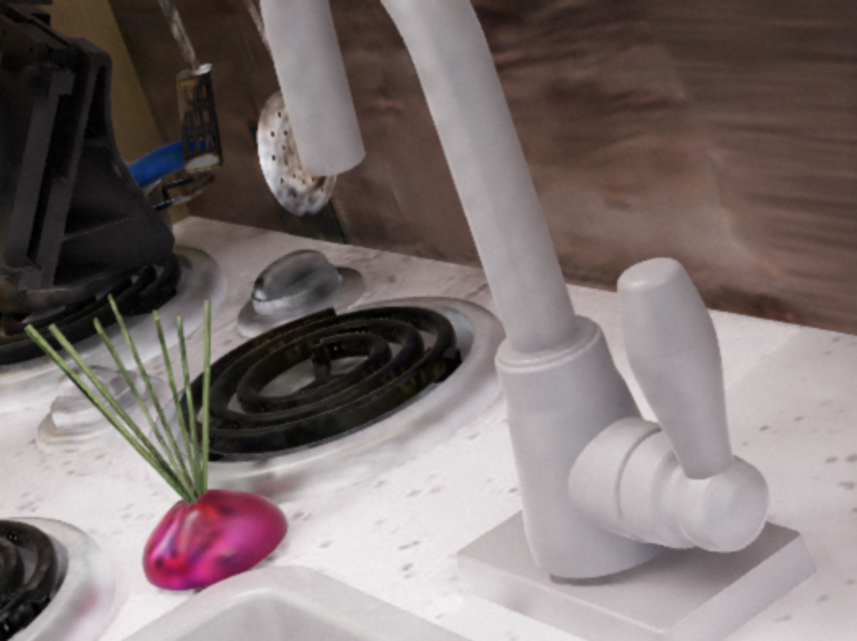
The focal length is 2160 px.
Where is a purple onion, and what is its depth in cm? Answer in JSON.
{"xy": [204, 540], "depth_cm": 66.6}
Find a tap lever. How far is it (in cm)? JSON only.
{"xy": [653, 317], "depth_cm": 50.2}
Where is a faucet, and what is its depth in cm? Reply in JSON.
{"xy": [470, 154], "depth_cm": 53.3}
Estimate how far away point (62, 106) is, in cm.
82.9
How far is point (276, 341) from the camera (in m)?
0.791
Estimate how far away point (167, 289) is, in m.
0.898
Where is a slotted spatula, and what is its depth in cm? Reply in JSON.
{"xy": [196, 159], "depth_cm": 87.8}
